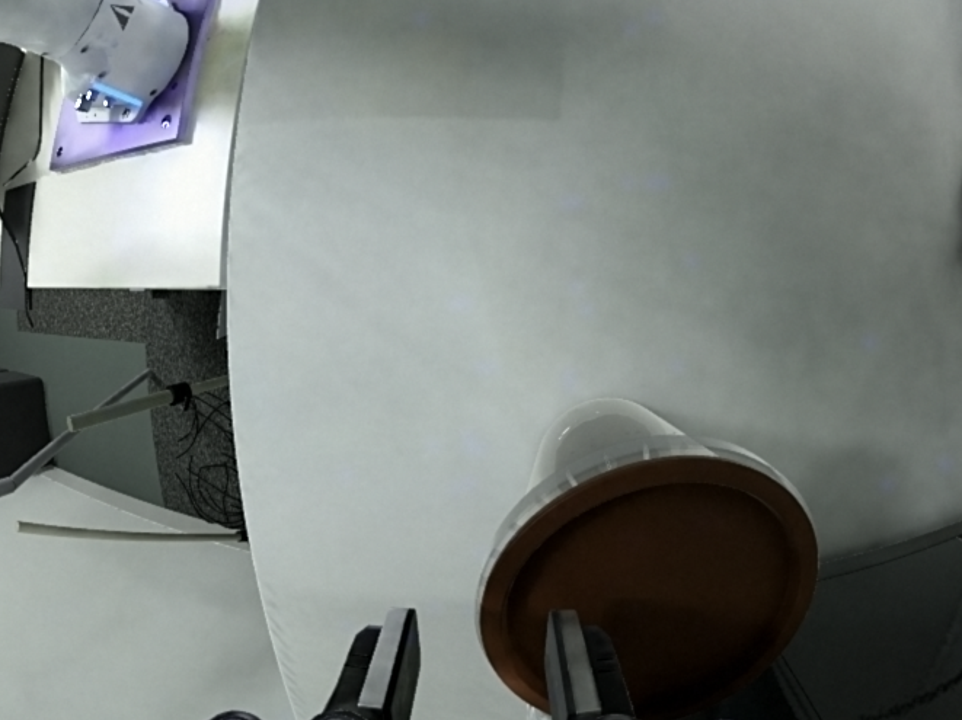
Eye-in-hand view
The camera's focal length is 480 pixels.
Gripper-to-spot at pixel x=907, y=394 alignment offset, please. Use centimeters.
right: 26.7, then up: 2.3

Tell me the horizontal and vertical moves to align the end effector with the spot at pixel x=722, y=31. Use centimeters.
right: 14.1, then up: 24.1

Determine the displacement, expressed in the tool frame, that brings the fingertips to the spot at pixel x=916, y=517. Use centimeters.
right: 30.0, then down: 6.9, then forward: 10.9

